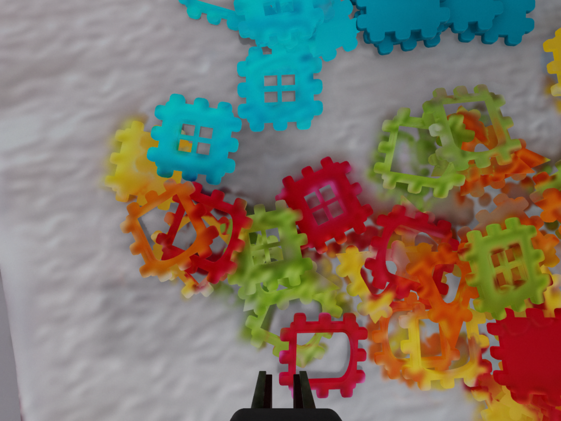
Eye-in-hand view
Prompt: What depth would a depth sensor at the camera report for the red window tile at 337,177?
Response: 6.3 inches.

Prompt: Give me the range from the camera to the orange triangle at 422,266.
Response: 5.8 inches.

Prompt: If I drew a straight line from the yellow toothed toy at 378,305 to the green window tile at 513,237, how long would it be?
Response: 3.5 inches.

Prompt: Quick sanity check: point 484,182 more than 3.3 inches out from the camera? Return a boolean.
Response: True

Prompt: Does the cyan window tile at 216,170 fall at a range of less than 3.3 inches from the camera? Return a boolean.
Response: False

